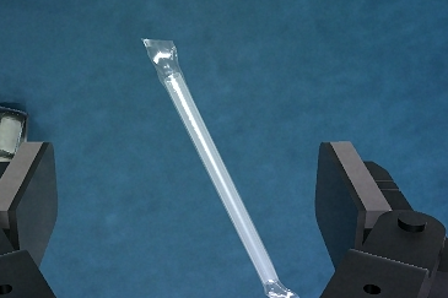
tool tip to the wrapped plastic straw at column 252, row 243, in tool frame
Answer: 49 mm to the right, 184 mm down and 262 mm forward
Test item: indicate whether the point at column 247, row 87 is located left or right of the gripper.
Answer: right
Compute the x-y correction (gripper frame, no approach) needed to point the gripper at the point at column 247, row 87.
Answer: 42 mm to the right and 70 mm down
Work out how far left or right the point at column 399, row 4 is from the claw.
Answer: 138 mm to the right
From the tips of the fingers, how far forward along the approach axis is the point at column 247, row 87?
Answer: roughly 275 mm
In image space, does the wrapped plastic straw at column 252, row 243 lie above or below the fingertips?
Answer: below
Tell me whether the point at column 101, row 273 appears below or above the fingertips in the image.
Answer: below
